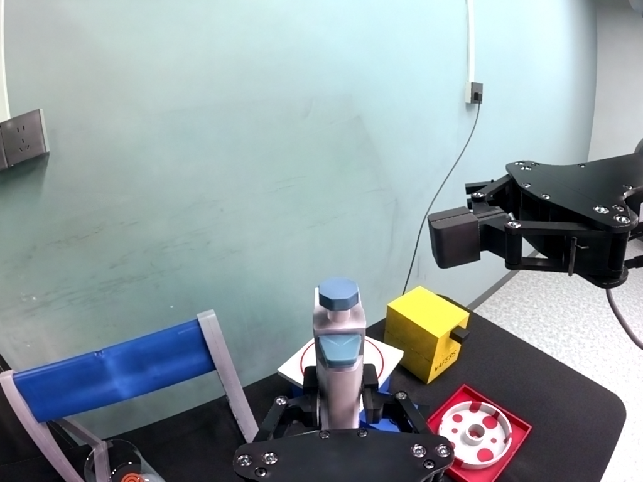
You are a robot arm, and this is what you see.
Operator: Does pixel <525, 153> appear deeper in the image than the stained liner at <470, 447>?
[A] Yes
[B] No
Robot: [A]
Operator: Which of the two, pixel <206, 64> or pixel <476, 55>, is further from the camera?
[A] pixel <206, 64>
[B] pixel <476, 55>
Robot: [B]
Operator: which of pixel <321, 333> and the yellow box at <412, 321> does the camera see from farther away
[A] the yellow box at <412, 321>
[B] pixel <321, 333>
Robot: [A]
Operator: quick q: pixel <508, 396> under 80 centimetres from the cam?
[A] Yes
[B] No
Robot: [A]
